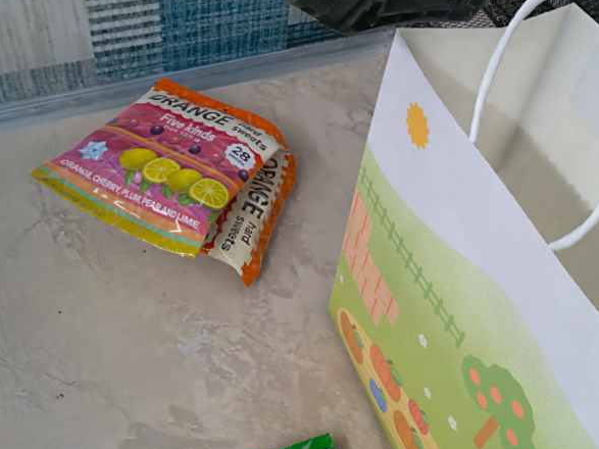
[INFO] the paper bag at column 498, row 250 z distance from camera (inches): 12
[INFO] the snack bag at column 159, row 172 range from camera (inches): 21
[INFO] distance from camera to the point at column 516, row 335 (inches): 12
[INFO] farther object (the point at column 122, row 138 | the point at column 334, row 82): point at column 334, row 82
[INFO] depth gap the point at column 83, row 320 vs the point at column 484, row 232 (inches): 9
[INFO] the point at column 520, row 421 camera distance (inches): 13
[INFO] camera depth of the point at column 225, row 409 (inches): 20
